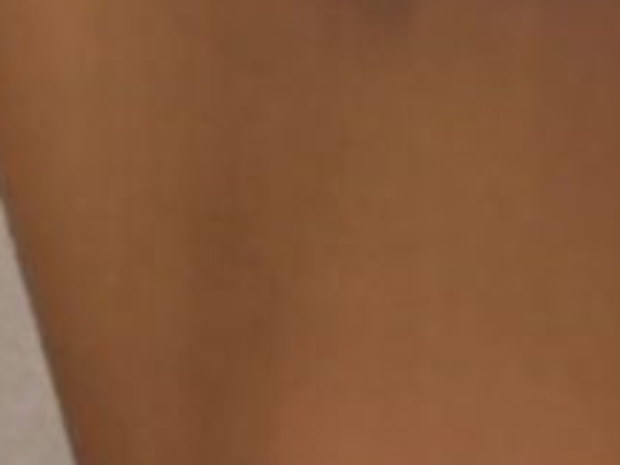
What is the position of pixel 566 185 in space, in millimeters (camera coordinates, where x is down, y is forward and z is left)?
(-4, 160, -23)

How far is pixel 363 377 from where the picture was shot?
0.17 meters

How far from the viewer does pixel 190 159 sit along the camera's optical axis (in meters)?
0.18

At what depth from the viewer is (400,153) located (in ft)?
0.54

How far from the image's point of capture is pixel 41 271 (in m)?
0.18

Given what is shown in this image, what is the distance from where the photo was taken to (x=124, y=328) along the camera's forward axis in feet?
0.59

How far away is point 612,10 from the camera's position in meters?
0.16

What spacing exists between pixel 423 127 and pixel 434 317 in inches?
0.68

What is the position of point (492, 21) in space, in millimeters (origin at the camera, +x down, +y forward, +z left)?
(-19, 162, -16)

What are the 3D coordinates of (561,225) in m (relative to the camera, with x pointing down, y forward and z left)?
(-0.001, 0.160, -0.022)

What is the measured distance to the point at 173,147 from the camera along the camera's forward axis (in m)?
0.18

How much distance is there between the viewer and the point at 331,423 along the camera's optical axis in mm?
170

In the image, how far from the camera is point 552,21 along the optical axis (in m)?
0.16
